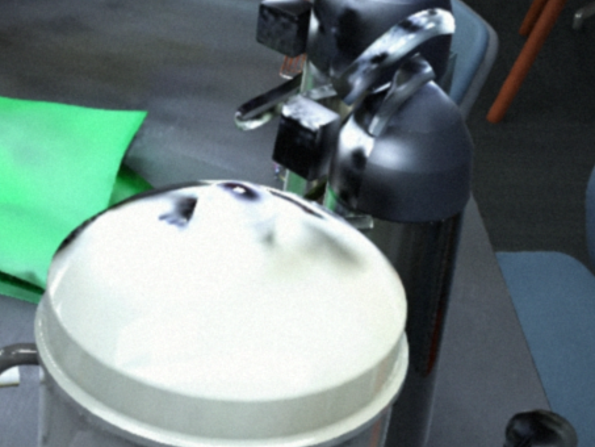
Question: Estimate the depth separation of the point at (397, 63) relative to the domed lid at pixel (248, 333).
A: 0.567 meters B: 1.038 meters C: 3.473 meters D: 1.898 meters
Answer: A

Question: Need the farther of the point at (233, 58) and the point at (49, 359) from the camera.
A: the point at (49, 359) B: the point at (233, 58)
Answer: B

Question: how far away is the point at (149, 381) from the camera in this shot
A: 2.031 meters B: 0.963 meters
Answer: B

